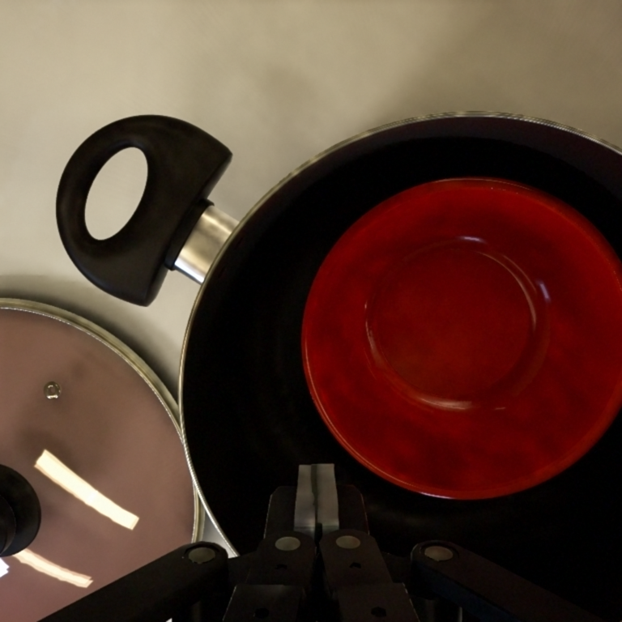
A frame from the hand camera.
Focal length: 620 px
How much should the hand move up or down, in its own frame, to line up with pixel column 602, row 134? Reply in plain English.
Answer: You'd move 119mm up.
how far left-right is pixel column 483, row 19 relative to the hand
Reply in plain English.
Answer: Probably 91mm right.
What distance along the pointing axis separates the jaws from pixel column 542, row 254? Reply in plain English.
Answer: 167mm along the approach axis.
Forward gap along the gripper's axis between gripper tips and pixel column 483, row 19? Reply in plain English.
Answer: About 189mm along the axis.
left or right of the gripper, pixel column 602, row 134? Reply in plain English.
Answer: Going by the photo, right.
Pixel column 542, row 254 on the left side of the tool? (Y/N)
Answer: N
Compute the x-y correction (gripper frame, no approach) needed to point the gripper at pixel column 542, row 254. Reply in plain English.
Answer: You'd move 122mm right and 55mm up.
